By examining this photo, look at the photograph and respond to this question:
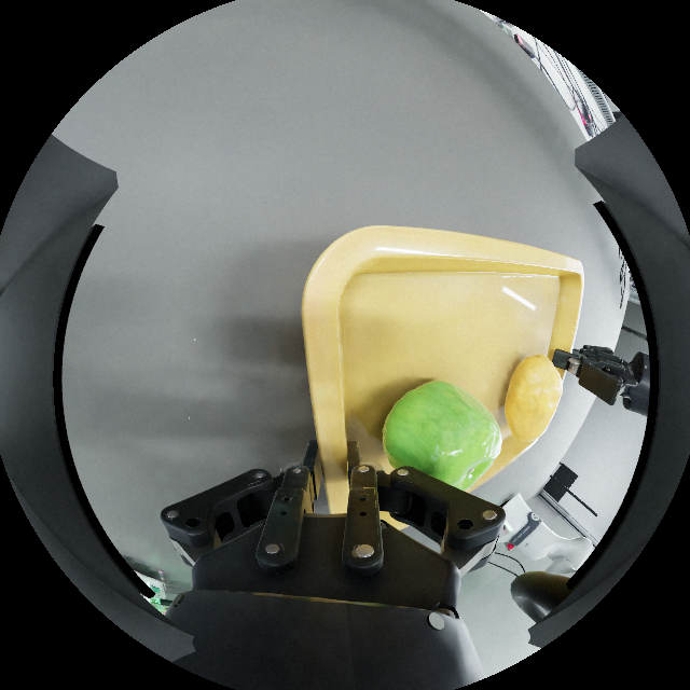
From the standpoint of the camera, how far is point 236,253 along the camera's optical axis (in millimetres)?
138

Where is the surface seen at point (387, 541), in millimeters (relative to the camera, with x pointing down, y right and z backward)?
(64, 14, -63)

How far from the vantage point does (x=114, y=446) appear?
143 mm

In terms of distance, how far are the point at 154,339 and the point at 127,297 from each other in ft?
0.116

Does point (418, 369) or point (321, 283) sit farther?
point (418, 369)

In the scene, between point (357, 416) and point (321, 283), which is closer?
point (321, 283)

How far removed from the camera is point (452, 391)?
0.142 meters

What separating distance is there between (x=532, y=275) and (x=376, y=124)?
7.63 inches

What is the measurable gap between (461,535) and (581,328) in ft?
1.917

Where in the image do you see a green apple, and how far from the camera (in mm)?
(457,426), 121 mm

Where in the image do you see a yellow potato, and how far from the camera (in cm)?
[530, 388], 18.2 cm

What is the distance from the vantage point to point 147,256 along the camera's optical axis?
0.116 m

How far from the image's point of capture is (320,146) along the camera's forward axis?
0.128 metres

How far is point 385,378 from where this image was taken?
0.161 m

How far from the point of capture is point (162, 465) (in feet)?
0.544

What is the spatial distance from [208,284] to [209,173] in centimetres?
7.3

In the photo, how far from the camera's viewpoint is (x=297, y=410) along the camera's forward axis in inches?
7.58

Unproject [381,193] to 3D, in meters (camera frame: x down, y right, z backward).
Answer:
(-0.108, 0.026, -0.154)

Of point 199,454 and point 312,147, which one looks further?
point 199,454
